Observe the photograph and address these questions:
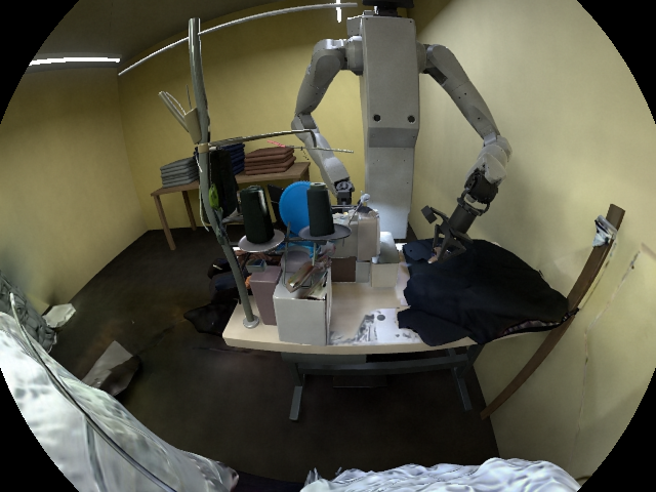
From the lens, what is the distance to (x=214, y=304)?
1.379 m

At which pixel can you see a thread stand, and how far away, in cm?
[198,130], 36.5 cm

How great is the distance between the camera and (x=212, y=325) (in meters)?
1.272

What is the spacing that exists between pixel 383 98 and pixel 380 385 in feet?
4.034

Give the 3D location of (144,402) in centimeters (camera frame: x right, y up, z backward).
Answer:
(-111.4, -94.6, -93.5)

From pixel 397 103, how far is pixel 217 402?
5.291 ft

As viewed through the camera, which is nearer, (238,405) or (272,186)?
(272,186)

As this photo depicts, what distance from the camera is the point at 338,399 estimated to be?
1071mm

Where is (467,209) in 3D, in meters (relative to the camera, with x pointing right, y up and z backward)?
(0.329, 0.086, -0.497)

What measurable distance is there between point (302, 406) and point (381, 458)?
1.576ft

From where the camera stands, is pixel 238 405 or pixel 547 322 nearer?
pixel 547 322

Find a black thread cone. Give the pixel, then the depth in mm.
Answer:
[251, 215], 440 mm

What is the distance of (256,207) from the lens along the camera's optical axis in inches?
17.13

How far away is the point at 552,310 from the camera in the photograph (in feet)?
1.555

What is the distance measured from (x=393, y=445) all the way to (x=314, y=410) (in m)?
0.431

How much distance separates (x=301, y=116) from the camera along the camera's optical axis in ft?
3.409

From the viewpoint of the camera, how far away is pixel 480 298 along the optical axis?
1.899 feet

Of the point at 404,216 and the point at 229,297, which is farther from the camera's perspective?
the point at 404,216

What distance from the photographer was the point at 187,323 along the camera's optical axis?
155.3 cm
